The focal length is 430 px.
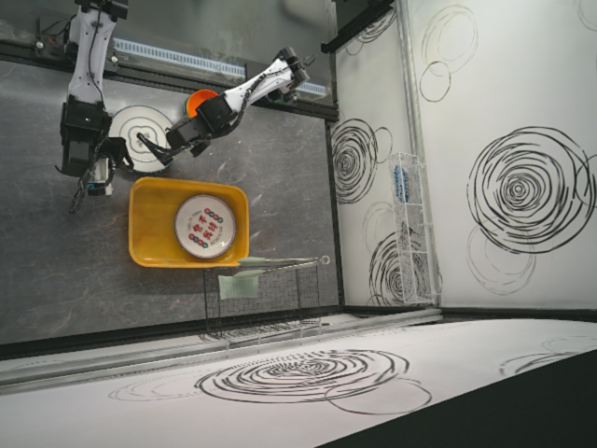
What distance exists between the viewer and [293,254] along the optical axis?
1506mm

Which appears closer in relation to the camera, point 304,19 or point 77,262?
point 77,262

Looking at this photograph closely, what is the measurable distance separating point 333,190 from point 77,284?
0.971m

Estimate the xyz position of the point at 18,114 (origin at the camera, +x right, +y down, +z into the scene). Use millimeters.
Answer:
(-715, -280, 1106)

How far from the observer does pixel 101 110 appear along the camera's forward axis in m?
0.909

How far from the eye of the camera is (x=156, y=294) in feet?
4.046

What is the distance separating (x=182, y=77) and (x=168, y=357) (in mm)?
903

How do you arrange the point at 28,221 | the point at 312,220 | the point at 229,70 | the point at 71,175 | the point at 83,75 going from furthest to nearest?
1. the point at 312,220
2. the point at 229,70
3. the point at 28,221
4. the point at 71,175
5. the point at 83,75

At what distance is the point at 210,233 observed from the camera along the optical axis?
133.9cm

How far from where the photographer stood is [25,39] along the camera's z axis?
3.724 feet

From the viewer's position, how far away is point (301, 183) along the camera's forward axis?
1.568m

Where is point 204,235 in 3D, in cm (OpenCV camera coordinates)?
(-28.7, 3.6, 132.8)

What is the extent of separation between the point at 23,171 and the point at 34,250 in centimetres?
20.3

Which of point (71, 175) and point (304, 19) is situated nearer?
point (71, 175)

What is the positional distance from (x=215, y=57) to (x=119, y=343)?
3.087ft

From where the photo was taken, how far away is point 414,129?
1.351 m

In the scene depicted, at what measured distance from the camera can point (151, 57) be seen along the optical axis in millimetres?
1317
